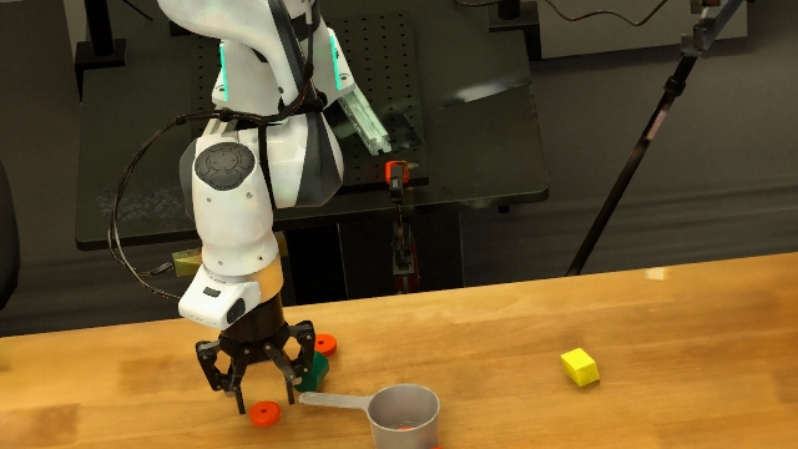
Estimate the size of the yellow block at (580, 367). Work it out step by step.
Actual size ~ 4.3 cm
Opposite edges: (573, 350), (587, 383)
Size in pixels = sqrt((587 - 573)**2 + (383 - 350)**2) = 36 px
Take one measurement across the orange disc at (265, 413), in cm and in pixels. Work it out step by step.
Actual size ~ 3.8 cm
Opposite edges: (249, 413), (281, 413)
Size in pixels = 281 - 249 = 32 px
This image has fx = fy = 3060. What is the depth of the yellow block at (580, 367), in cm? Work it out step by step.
Distance = focal length * actual size / size in pixels = 3060 * 4.3 / 36 = 365.5 cm
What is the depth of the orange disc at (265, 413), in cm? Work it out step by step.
Distance = focal length * actual size / size in pixels = 3060 * 3.8 / 32 = 363.4 cm
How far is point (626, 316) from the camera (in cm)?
373.6
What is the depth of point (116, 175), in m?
3.99
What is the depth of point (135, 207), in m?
3.92
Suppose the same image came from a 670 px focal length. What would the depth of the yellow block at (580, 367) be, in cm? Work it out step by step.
Distance = focal length * actual size / size in pixels = 670 * 4.3 / 36 = 80.0 cm
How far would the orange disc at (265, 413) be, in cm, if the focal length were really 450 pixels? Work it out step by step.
Distance = focal length * actual size / size in pixels = 450 * 3.8 / 32 = 53.4 cm
